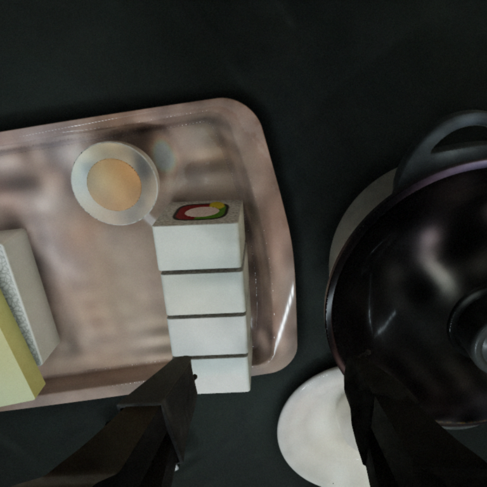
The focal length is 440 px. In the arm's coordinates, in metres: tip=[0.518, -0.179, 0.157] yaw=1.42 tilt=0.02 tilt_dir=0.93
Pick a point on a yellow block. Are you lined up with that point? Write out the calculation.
Yellow block: pixel (12, 378)
Where the gripper would land: (269, 267)
Offset right in the picture: about -0.127 m
Offset up in the picture: about -0.047 m
Picture right, in the arm's axes = (cos(yaw), sin(yaw)) = (cos(1.42), sin(1.42)) = (0.150, 0.989)
Picture up, in the arm's axes = (-sin(yaw), cos(yaw)) = (-0.989, 0.150)
Move = offset right * picture right + offset up * picture up = -0.127 * (0.150, 0.989) + (-0.047) * (-0.989, 0.150) = (0.027, -0.133) m
Target = tip + move = (0.518, -0.179) + (0.027, -0.133) = (0.545, -0.312) m
Distance to move = sqrt(0.027^2 + (-0.133)^2) = 0.136 m
Lined up (within 0.02 m)? 0.136 >= 0.02, so no
